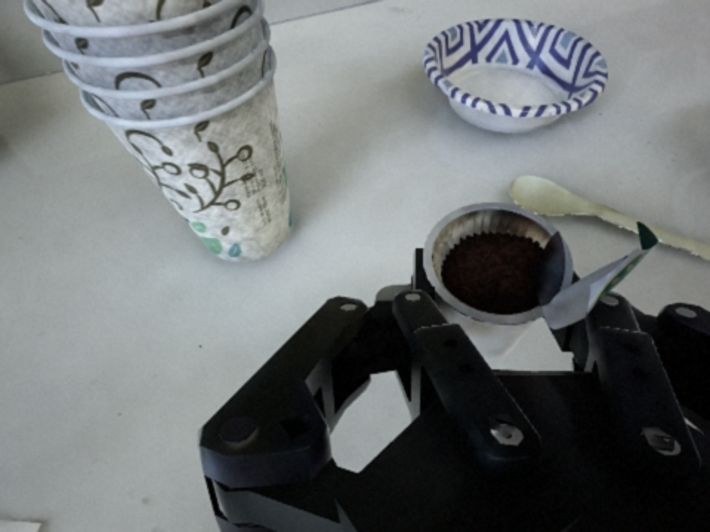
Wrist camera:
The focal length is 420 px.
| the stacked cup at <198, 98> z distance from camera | 7.1in |
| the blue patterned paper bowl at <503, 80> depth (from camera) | 15.2in |
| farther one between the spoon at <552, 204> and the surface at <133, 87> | the spoon at <552, 204> |
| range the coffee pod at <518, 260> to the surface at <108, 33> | 6.4in |
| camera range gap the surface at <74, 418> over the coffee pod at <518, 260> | 3.2in |
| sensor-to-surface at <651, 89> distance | 14.4in |
